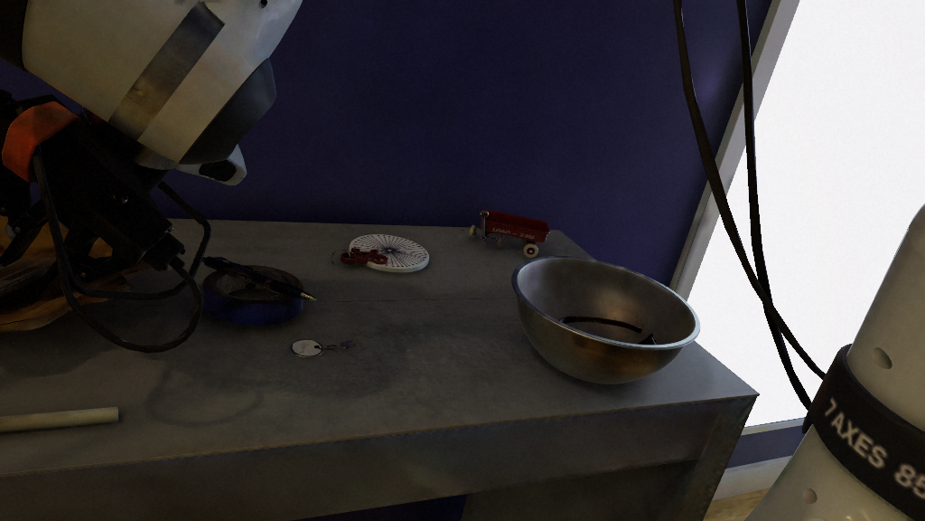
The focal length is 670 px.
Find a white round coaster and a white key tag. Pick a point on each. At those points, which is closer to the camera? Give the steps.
White round coaster: pixel (406, 251), depth ≈ 88.2 cm
White key tag: pixel (307, 345), depth ≈ 64.8 cm
Comparison: 64.8 < 88.2
Answer: white key tag
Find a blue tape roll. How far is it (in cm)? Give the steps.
Pixel: (253, 309)
Edge pixels: (202, 289), (290, 319)
Size in pixels = √((290 − 202)² + (319 − 289)²) = 93 px
Real size ≈ 8.9 cm
Distance from the camera = focal length × real size ÷ size in pixels = 670 × 8.9 ÷ 93 = 64.1 cm
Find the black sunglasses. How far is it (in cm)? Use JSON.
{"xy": [635, 328], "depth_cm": 74.7}
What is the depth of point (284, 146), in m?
0.885
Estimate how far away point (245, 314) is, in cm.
64.9
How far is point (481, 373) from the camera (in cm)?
66.6
